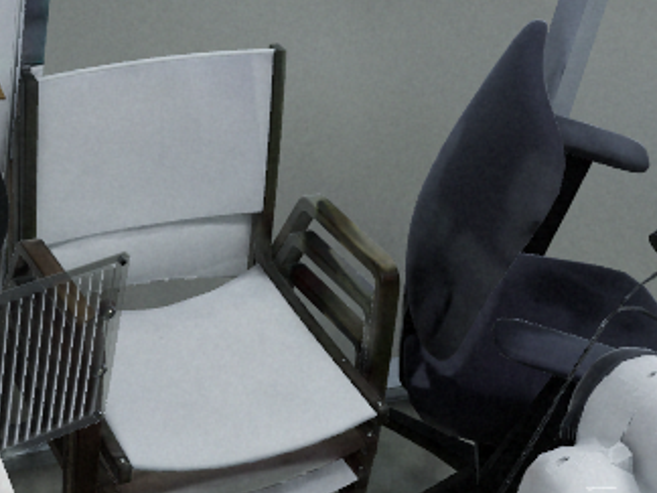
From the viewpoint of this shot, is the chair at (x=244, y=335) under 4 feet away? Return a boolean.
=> False
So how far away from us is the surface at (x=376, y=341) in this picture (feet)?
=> 8.9 feet.
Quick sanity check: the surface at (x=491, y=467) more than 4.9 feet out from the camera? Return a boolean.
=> True
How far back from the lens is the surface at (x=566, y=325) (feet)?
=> 10.1 feet.
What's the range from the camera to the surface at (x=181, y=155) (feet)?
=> 9.4 feet.
